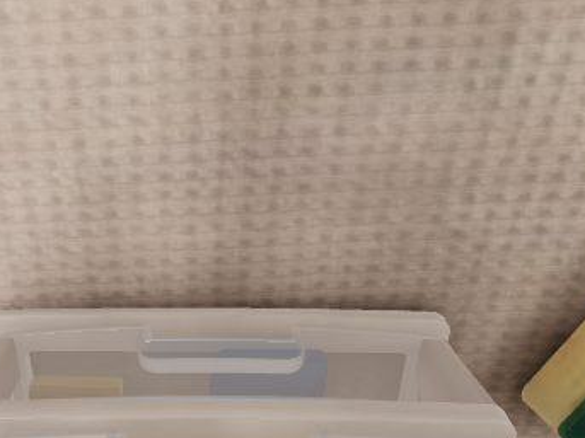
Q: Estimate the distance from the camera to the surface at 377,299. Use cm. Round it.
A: 26
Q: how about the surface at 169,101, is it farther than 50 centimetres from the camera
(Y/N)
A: N.
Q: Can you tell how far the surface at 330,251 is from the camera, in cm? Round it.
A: 24
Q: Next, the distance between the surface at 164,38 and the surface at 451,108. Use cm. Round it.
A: 11
